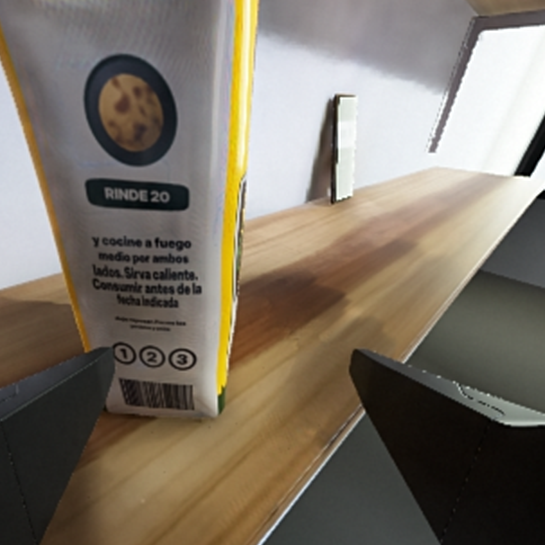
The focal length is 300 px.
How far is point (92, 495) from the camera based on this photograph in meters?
0.107

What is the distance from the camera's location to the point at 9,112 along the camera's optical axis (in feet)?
0.716

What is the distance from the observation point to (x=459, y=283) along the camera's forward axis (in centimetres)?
35.7

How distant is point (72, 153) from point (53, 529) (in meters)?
0.144

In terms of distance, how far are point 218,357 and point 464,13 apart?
41.44 inches

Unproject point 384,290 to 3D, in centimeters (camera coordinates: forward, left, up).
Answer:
(32.2, -10.1, -2.7)

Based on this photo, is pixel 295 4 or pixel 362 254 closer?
pixel 362 254

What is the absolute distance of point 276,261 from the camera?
0.355m

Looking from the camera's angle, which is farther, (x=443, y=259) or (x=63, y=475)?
(x=443, y=259)

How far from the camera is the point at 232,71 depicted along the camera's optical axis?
95 millimetres

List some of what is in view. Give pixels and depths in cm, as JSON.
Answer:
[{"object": "food pack", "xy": [126, 175], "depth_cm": 9.6}]

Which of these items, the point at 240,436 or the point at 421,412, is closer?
the point at 421,412

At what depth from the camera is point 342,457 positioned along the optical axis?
1.320 m

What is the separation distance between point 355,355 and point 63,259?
0.384 ft

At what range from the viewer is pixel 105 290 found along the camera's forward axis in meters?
0.112

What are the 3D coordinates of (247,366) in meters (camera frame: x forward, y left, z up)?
(0.196, 0.021, -0.068)

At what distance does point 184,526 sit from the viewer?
0.346ft

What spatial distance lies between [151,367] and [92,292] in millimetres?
45
